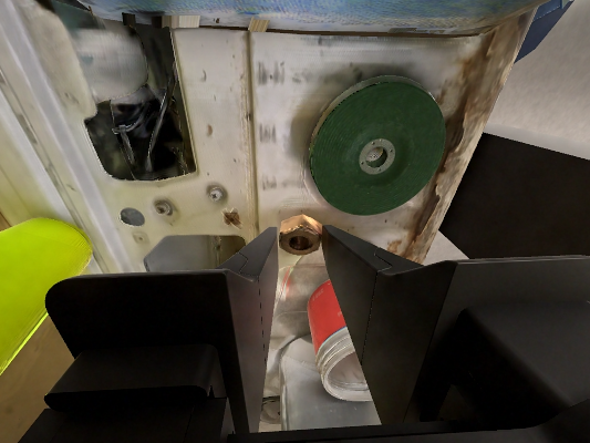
distance from camera to the green grinding disc at (345,151) (inches) = 7
the green grinding disc at (345,151) / the large nut at (295,227) distance (inches) = 4
est. distance point (565,217) to point (376,142) (inches) = 8
range to the large nut at (295,227) (inches) = 4
depth of point (526,215) (inches) = 10
